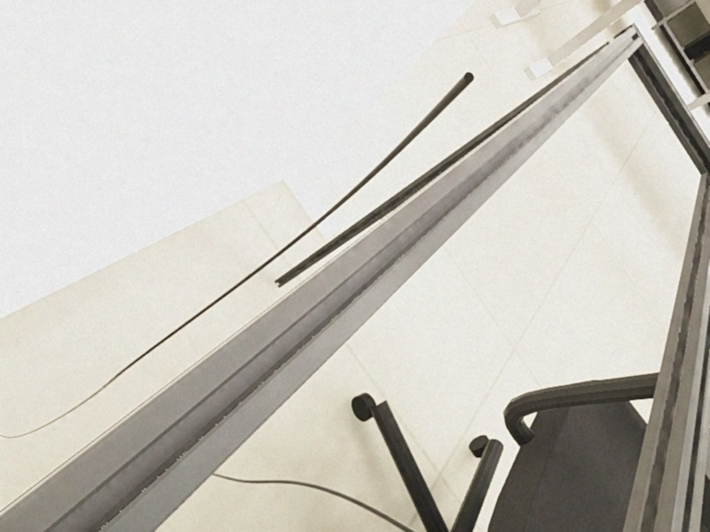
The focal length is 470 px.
The Euclidean distance from the cable @ (461, 83) to pixel (390, 230) measures 8.2 cm.
The distance from pixel (127, 522) to pixel (66, 505) is 1.1 cm.
Depth-wise, of pixel (692, 219) and the cable @ (461, 83), the nearer is the cable @ (461, 83).
Weighing pixel (127, 522) against pixel (706, 433) for camera distance, the nearer is pixel (127, 522).
The distance from the camera to pixel (689, 312) is 32.3 cm.
Pixel (390, 230) appears at a camera distance of 15.4 cm.
